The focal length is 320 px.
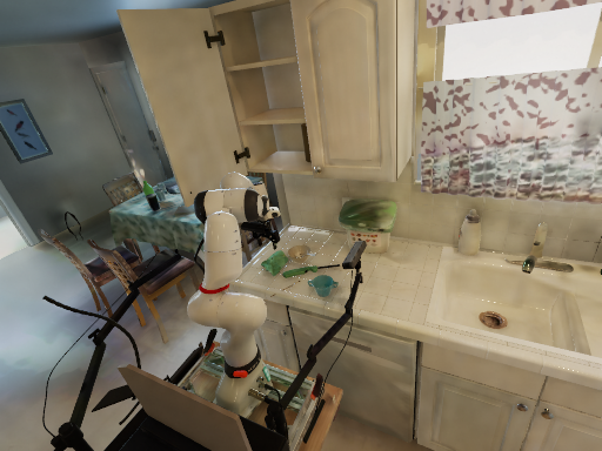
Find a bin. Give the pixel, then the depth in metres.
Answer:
(355, 217), 1.630 metres

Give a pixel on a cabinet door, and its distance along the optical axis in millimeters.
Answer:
(329, 54), 1188 millimeters

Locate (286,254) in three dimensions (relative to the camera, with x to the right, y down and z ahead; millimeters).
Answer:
(-84, 164, 1828)

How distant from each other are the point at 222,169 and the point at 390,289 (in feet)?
3.146

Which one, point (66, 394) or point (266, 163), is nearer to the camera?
point (266, 163)

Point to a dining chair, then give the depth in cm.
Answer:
(102,276), 267.9 cm

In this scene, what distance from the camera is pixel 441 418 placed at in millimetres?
1437

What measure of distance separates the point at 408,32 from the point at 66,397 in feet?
9.987

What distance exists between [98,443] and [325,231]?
6.226 ft

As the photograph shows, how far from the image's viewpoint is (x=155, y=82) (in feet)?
3.911

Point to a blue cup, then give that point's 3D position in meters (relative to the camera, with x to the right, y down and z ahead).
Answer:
(325, 284), at (0.114, 0.281, 1.524)

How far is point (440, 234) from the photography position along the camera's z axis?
1672 mm

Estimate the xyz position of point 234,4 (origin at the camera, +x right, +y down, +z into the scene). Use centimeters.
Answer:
(-26.5, -88.4, 128.2)

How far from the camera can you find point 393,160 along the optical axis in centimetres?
127.3

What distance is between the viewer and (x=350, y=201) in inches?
69.12

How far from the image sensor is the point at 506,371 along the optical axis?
1150 millimetres

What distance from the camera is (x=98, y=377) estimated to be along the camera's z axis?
2.398 meters

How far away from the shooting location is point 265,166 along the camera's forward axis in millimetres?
1671

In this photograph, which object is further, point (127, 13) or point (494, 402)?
point (494, 402)

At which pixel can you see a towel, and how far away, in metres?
[281,260], 1.760 metres

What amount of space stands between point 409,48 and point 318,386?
129.5 centimetres

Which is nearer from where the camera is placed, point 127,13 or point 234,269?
point 234,269
